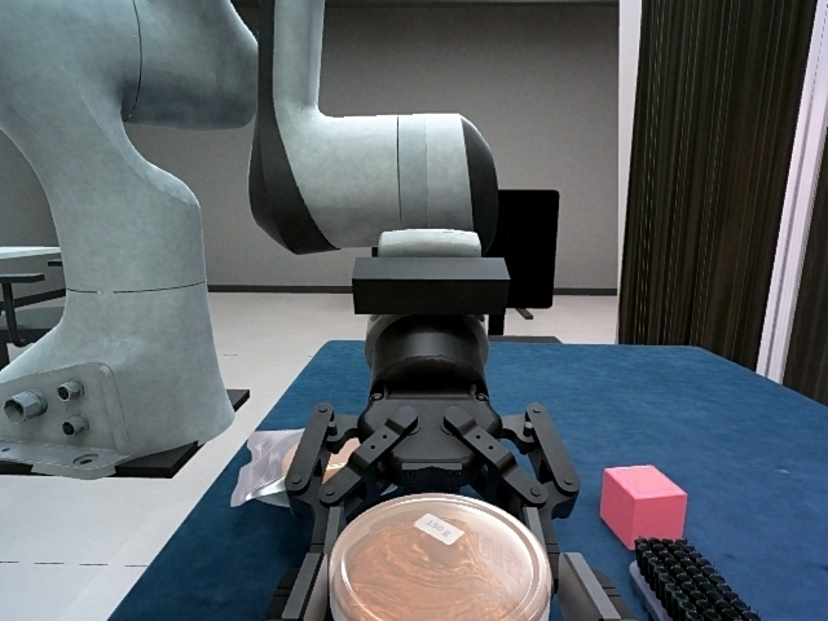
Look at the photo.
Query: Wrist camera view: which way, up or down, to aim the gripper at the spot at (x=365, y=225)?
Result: up
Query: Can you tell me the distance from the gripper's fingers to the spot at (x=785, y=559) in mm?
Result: 248 mm
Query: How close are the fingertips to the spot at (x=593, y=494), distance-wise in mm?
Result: 218 mm
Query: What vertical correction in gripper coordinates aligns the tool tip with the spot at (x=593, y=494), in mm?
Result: down by 49 mm
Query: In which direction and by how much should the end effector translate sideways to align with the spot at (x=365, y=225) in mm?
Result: left by 45 mm
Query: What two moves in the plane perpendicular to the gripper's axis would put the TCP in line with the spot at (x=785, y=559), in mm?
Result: right by 216 mm and down by 60 mm
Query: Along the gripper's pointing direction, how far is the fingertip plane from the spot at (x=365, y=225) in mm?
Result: 163 mm
